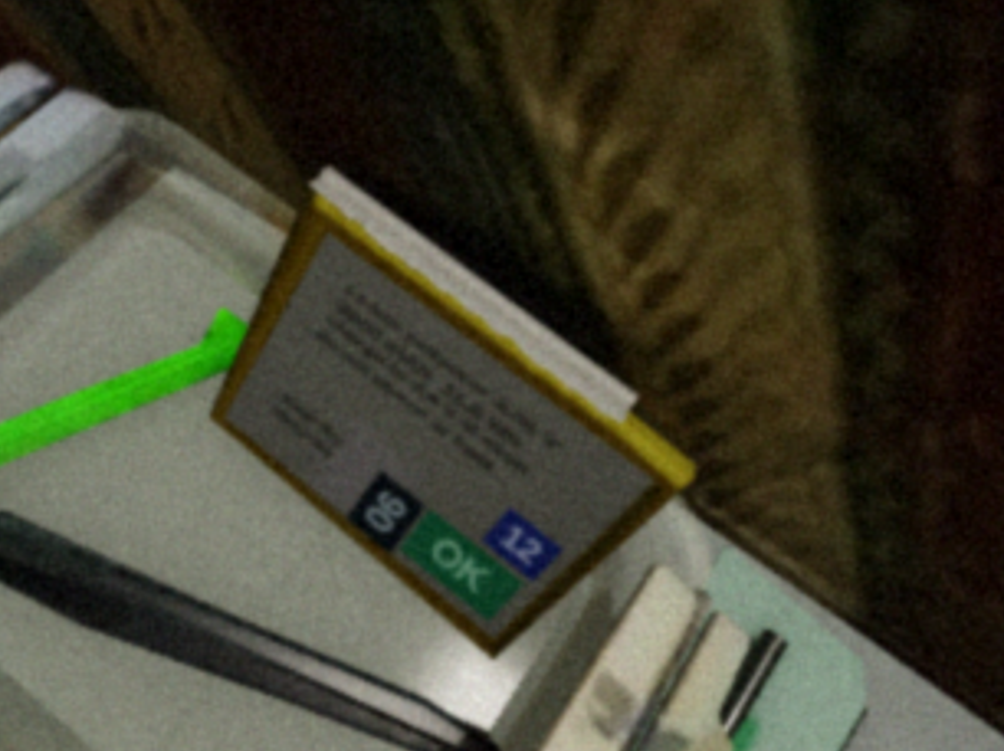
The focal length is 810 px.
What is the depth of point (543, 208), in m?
0.14
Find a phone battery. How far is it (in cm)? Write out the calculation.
Pixel: (556, 464)
Edge pixels: (266, 284), (595, 567)
Size in the image = √((595 − 266)² + (567 − 284)²) = 434 px
Actual size ≈ 8.8 cm
Distance = focal length × actual size ÷ size in the image = 810 × 8.8 ÷ 434 = 16.4 cm
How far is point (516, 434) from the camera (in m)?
0.16
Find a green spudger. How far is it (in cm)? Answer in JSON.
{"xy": [168, 378], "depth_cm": 19.5}
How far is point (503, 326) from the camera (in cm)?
15.3
